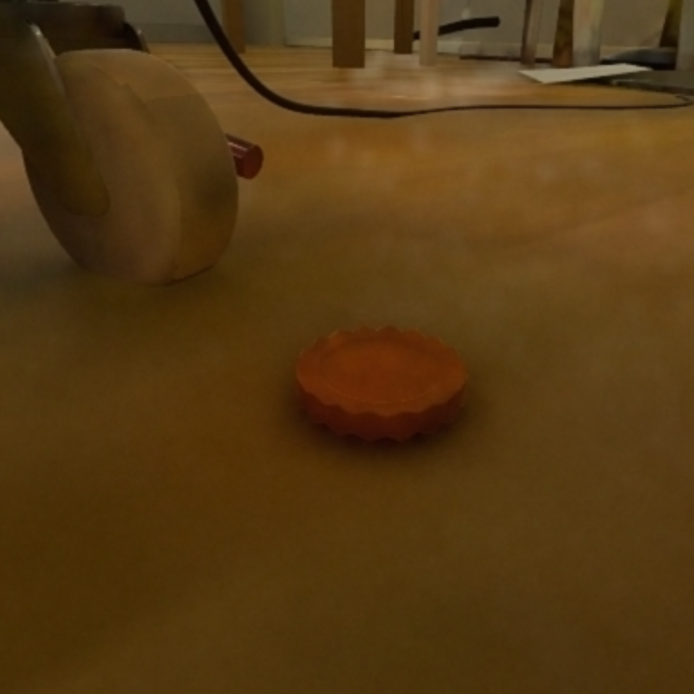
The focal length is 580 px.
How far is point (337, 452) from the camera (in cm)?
9.6
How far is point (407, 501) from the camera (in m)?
0.086
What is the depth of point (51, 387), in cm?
11.1
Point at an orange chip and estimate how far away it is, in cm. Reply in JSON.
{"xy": [365, 365], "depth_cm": 11.0}
